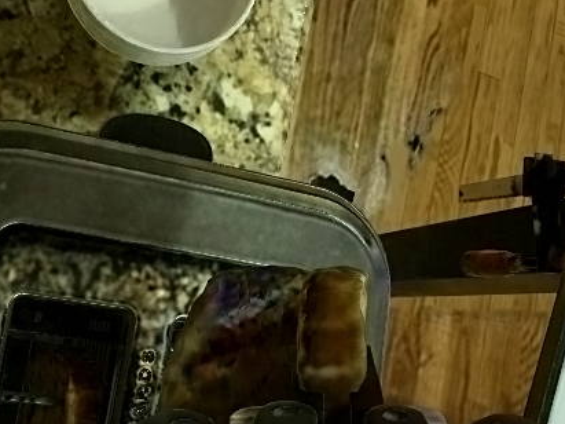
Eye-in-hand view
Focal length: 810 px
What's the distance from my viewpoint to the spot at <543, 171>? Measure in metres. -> 0.712
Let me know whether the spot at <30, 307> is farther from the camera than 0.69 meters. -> No
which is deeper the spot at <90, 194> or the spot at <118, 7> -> spot at <118, 7>
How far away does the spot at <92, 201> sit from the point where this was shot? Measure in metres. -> 0.274
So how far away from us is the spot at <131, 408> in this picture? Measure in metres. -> 0.281
